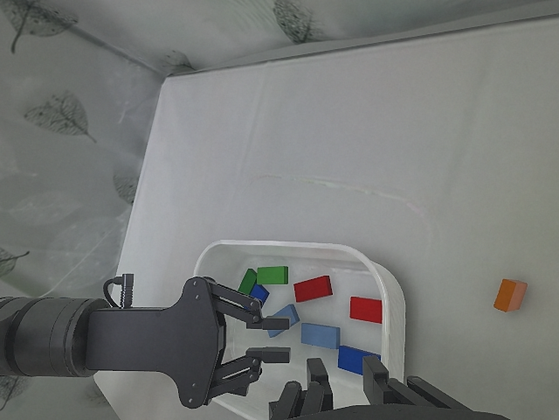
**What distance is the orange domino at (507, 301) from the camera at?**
22.4cm

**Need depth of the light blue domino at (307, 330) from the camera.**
36.0cm

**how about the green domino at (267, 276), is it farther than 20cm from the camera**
yes

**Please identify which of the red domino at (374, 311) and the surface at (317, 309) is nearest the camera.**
the red domino at (374, 311)

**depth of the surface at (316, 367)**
17.3cm

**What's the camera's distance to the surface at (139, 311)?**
26.3cm

